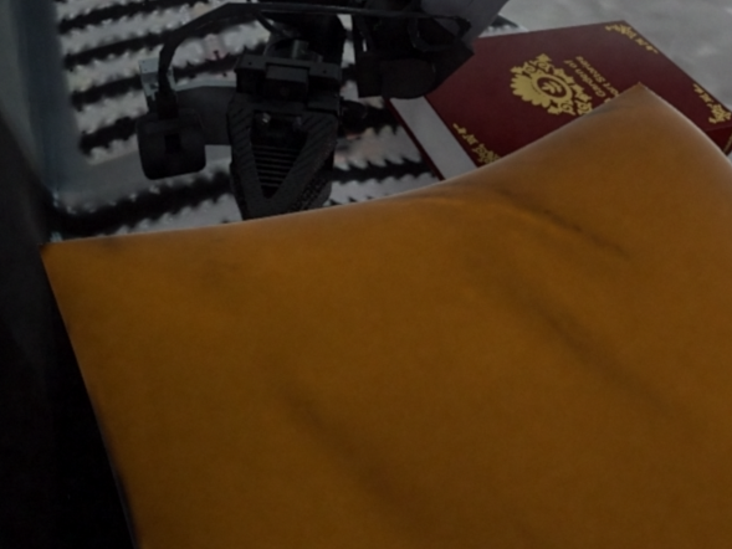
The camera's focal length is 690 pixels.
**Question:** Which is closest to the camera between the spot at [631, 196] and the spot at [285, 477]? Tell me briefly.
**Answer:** The spot at [285, 477] is nearer the lens.

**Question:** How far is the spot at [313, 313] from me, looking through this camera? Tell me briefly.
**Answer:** Maybe 28.6 cm.

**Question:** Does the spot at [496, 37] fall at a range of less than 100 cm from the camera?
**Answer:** yes

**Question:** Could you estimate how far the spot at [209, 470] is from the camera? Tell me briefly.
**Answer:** Somewhere near 25.9 cm.

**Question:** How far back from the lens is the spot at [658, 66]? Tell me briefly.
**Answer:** The depth is 68.0 cm.

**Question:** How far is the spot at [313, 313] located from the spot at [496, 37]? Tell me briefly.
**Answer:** Best guess: 47.3 cm.

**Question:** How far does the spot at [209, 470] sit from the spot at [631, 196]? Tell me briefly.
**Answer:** 22.9 cm

